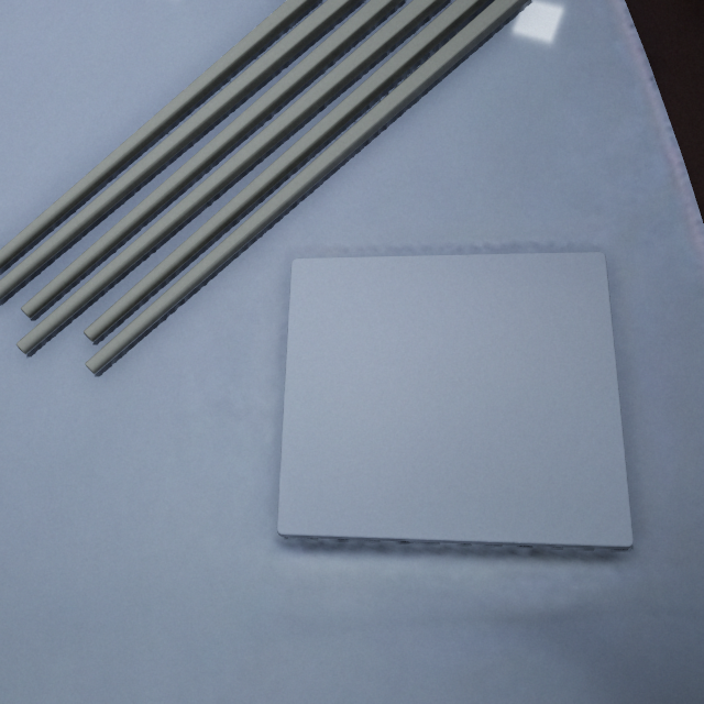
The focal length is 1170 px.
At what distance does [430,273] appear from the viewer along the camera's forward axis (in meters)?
0.34

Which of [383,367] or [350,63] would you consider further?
[350,63]

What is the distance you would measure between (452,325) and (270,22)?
119 mm

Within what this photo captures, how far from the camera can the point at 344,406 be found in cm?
32.2

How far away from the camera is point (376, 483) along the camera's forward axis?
31.3 centimetres

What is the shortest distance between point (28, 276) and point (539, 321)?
149mm

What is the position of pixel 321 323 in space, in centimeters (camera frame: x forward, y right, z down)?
(33.2, -0.9, -0.8)

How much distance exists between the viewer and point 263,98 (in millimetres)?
361

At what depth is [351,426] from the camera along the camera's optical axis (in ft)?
1.05

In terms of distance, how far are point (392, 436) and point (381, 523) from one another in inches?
0.95

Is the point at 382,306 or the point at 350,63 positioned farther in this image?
the point at 350,63

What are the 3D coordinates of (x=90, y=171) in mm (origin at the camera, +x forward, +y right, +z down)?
(355, -79, -55)

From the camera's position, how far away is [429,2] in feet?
1.22

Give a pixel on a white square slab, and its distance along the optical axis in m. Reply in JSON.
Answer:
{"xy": [519, 458], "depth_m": 0.314}

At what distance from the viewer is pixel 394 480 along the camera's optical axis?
313 millimetres

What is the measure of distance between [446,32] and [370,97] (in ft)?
0.11

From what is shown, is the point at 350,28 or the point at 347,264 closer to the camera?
the point at 347,264

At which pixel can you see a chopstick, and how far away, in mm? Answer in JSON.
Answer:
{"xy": [284, 87], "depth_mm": 362}

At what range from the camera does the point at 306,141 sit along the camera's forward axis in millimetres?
354
